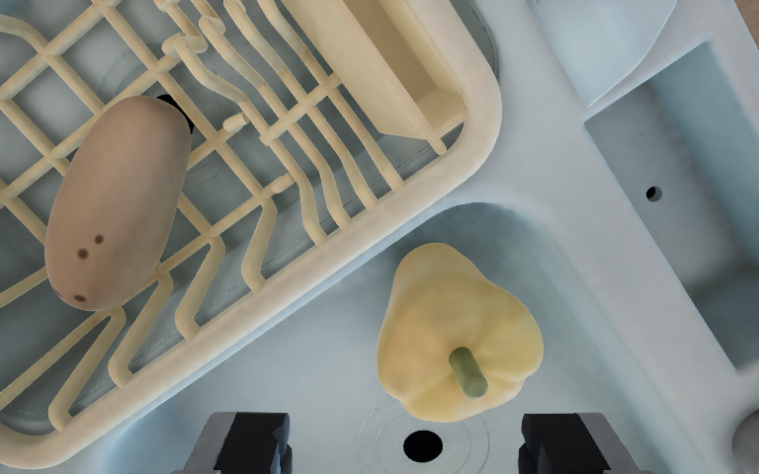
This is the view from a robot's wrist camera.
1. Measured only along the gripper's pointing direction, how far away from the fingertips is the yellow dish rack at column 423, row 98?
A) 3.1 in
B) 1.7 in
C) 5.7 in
A
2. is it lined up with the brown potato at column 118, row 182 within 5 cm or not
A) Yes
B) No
B
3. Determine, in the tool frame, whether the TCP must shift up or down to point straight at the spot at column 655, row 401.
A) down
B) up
A
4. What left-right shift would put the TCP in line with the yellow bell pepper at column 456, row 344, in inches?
0.7 in to the right
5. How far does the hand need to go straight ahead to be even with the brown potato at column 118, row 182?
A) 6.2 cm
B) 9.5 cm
A
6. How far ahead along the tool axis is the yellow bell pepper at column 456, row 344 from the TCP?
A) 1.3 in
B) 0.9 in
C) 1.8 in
C
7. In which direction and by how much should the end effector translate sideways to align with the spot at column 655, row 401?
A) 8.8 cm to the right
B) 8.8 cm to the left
A
